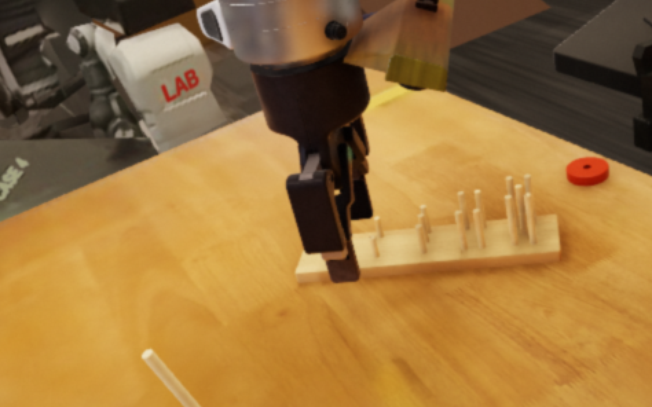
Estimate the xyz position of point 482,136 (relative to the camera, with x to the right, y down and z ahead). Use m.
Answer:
(0.162, -0.069, 0.810)

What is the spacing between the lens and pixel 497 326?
1.827ft

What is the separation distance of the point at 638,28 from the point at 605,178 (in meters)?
0.306

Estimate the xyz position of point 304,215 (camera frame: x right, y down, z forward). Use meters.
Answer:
(-0.014, 0.008, 0.512)

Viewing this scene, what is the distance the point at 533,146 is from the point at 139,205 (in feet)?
1.395

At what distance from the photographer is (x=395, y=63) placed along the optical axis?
460 mm

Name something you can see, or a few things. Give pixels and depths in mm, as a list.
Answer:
- wooden peg board (491, 245): 624 mm

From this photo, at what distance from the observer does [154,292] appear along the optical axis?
707 mm

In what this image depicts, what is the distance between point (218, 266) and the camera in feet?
2.358

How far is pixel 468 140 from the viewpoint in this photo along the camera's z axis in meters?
0.810

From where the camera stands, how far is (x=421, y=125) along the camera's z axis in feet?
2.845

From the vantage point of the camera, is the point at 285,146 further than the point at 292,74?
Yes

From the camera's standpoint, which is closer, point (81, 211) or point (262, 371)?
point (262, 371)

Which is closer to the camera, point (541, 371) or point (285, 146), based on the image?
point (541, 371)

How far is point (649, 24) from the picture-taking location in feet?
2.932

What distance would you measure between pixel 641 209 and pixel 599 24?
0.385 metres

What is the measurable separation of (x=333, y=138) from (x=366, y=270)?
14.7 centimetres

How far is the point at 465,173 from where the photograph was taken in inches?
29.64
